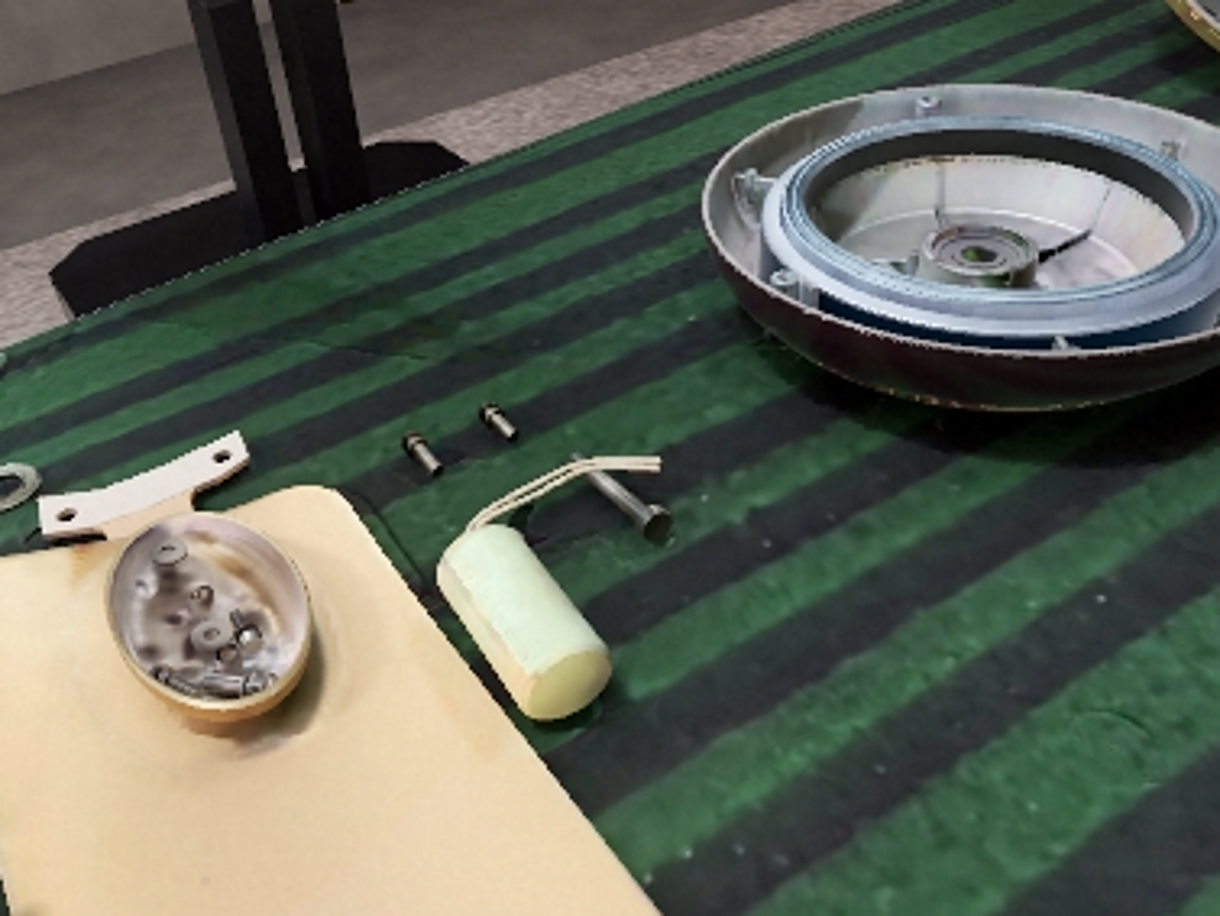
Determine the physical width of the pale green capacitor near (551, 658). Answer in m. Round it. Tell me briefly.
Probably around 0.03 m.
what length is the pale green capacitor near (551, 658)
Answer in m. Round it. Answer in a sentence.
It measures roughly 0.06 m.
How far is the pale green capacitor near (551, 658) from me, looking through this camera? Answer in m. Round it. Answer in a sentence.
The depth is 0.28 m.
